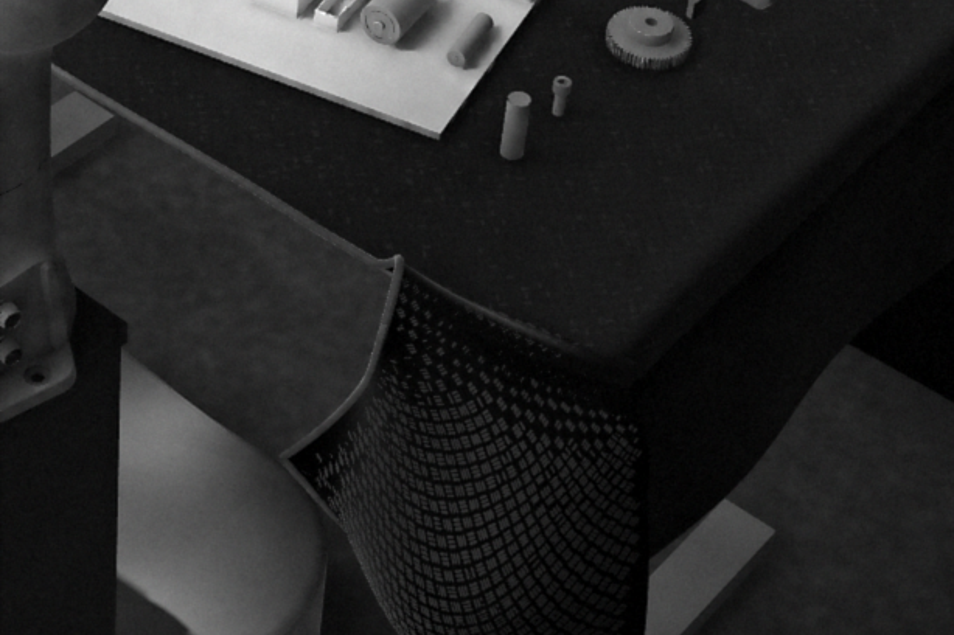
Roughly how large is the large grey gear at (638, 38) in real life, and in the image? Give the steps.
Real size ≈ 6.3 cm
Edge pixels: (605, 38), (691, 38)
Size in pixels = 691 - 605 = 86 px
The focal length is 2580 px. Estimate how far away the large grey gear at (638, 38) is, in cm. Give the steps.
Distance = focal length × real size / size in pixels = 2580 × 6.3 / 86 = 189.0 cm
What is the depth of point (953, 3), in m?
1.984
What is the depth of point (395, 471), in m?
1.649
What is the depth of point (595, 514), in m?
1.620
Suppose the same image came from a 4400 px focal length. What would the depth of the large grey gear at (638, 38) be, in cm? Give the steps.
Distance = focal length × real size / size in pixels = 4400 × 6.3 / 86 = 322.3 cm
